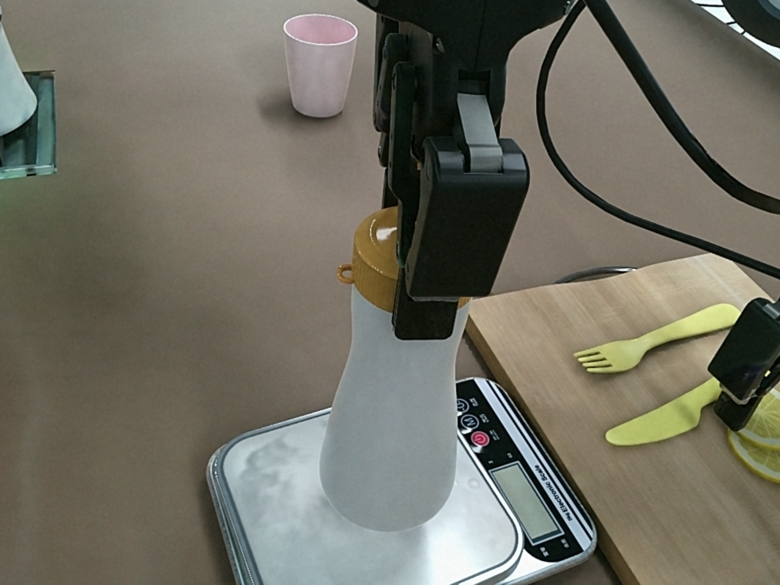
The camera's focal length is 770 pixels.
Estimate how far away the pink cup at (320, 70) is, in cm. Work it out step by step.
Real size ≈ 10.7 cm
Endpoints: (320, 14), (320, 117)
Size in pixels = 117 - 14 = 103 px
Distance = focal length × real size / size in pixels = 770 × 10.7 / 103 = 80.0 cm
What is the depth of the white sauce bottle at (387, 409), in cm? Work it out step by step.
Real size ≈ 5.9 cm
Endpoints: (332, 403), (457, 418)
Size in pixels = √((457 - 332)² + (418 - 403)²) = 126 px
Distance = focal length × real size / size in pixels = 770 × 5.9 / 126 = 36.1 cm
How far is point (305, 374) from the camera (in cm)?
54.4
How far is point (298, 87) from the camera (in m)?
0.80
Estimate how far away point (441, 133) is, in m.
0.23
